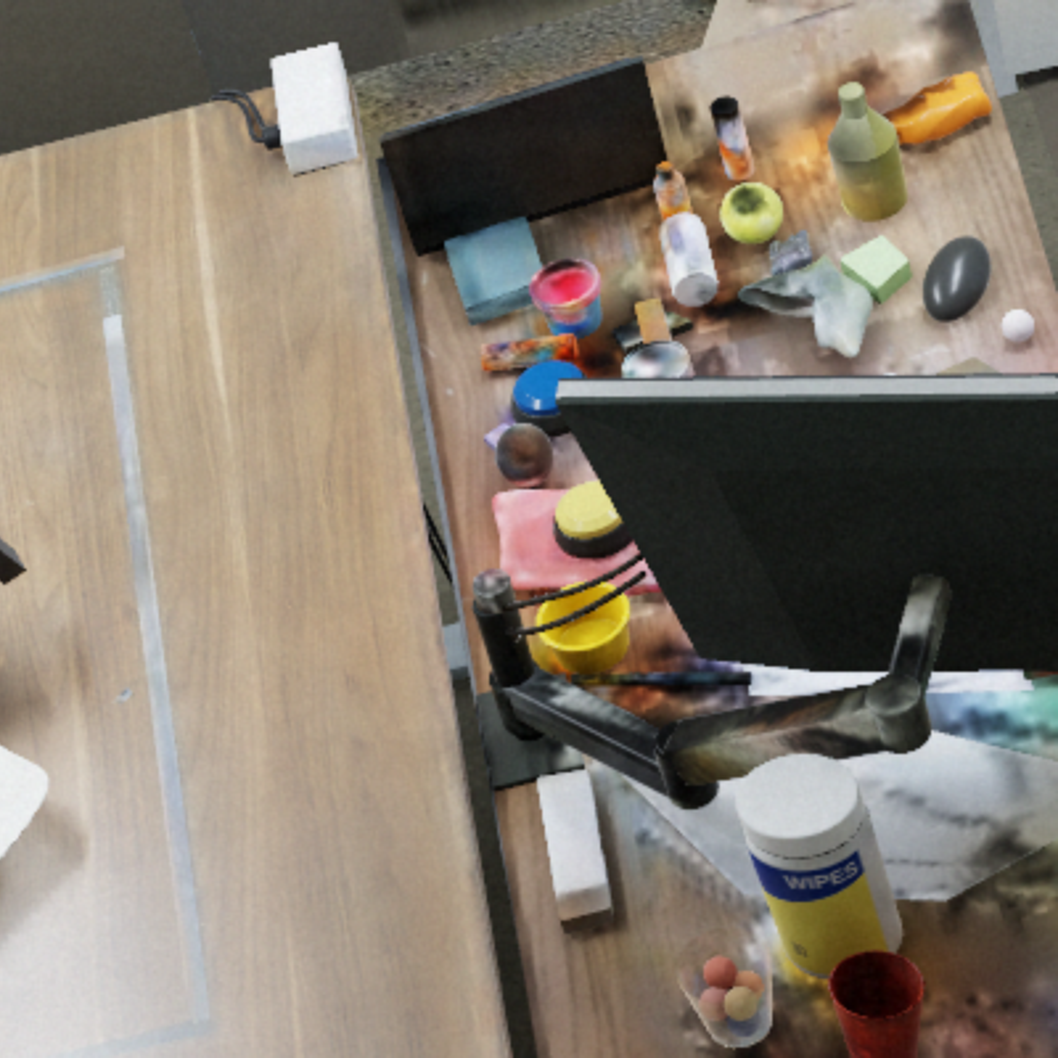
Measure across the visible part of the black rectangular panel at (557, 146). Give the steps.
Real size ≈ 26.6 cm
Endpoints: (396, 196), (656, 116)
Size in the image = √((656 − 396)² + (196 − 116)²) = 272 px
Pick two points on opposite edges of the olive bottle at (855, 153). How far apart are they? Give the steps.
Real size ≈ 6.8 cm
Endpoints: (830, 160), (899, 143)
Size in the image = √((899 − 830)² + (160 − 143)²) = 71 px
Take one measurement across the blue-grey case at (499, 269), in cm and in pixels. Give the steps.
Real size ≈ 8.4 cm
Endpoints: (458, 283), (539, 257)
Size in the image = √((539 − 458)² + (283 − 257)²) = 85 px
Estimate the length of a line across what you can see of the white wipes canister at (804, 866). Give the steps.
Real size ≈ 10.3 cm
Endpoints: (759, 882), (877, 843)
Size in the image = √((877 − 759)² + (882 − 843)²) = 124 px
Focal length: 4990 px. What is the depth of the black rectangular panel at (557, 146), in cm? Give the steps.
Depth = focal length × real size / size in the image = 4990 × 26.6 / 272 = 488.0 cm
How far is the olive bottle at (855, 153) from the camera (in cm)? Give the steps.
Depth = focal length × real size / size in the image = 4990 × 6.8 / 71 = 477.9 cm
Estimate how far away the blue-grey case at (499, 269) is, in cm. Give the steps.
Depth = focal length × real size / size in the image = 4990 × 8.4 / 85 = 493.1 cm
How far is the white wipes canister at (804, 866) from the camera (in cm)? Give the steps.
Depth = focal length × real size / size in the image = 4990 × 10.3 / 124 = 414.5 cm
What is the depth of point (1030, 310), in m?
4.721
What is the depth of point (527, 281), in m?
4.900
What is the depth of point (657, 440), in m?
4.112
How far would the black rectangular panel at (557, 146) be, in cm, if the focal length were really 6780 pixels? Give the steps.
Depth = focal length × real size / size in the image = 6780 × 26.6 / 272 = 663.0 cm
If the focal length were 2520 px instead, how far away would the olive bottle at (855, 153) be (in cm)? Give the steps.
Depth = focal length × real size / size in the image = 2520 × 6.8 / 71 = 241.4 cm
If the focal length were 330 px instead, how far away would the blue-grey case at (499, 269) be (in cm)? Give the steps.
Depth = focal length × real size / size in the image = 330 × 8.4 / 85 = 32.6 cm
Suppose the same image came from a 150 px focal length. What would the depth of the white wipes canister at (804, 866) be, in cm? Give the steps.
Depth = focal length × real size / size in the image = 150 × 10.3 / 124 = 12.5 cm
